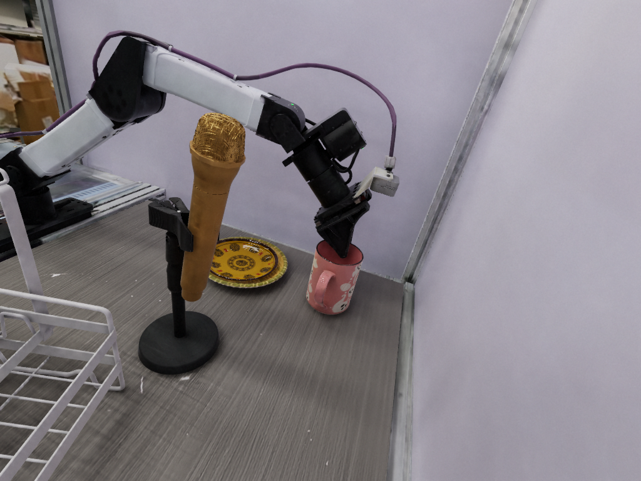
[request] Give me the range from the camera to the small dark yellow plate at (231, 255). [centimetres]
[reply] 65.7
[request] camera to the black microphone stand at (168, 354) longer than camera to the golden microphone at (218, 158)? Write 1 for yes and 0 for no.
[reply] 1
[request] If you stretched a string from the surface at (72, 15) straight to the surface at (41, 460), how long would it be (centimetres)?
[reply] 95.2
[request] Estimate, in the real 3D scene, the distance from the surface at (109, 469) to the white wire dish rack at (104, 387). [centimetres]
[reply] 8.0
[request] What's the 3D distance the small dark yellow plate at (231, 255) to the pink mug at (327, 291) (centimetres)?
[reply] 23.6
